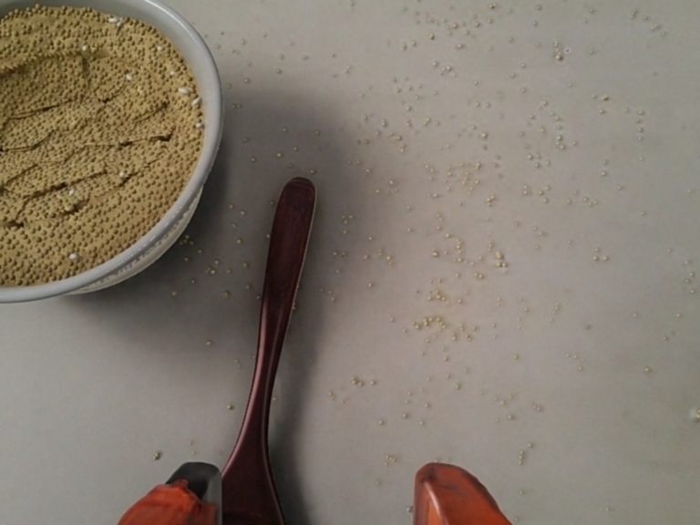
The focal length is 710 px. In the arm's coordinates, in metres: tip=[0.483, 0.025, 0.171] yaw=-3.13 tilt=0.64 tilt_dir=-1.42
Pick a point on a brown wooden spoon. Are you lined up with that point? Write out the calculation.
Brown wooden spoon: at (257, 504)
Going straight down, the gripper lands at: (358, 522)
Offset right in the image ≈ -0.033 m
Offset up in the image ≈ 0.004 m
Image right, in the arm's axes = (cos(yaw), sin(yaw)) = (cos(-3.13), sin(-3.13)) = (-1.000, -0.012)
Image up, in the arm's axes = (-sin(yaw), cos(yaw)) = (0.012, -1.000)
Move = offset right × image right + offset up × image up = -0.033 × (-1.000, -0.012) + 0.004 × (0.012, -1.000) = (0.033, -0.004) m
New position = tip + move = (0.483, 0.025) + (0.033, -0.004) = (0.516, 0.021) m
Length of the move = √(0.033² + (-0.004)²) = 0.033 m
Lined up (within 0.02 m)? 0.033 ≥ 0.02, so no
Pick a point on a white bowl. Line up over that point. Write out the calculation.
White bowl: at (144, 256)
Going straight down, the gripper lands at: (358, 522)
Offset right in the image ≈ -0.073 m
Offset up in the image ≈ 0.082 m
Image right, in the arm's axes = (cos(yaw), sin(yaw)) = (cos(-3.13), sin(-3.13)) = (-1.000, -0.012)
Image up, in the arm's axes = (-sin(yaw), cos(yaw)) = (0.012, -1.000)
Move = offset right × image right + offset up × image up = -0.073 × (-1.000, -0.012) + 0.082 × (0.012, -1.000) = (0.074, -0.081) m
New position = tip + move = (0.483, 0.025) + (0.074, -0.081) = (0.557, -0.056) m
Length of the move = √(0.074² + (-0.081)²) = 0.110 m
Lined up already (within 0.02 m)? 0.110 ≥ 0.02, so no
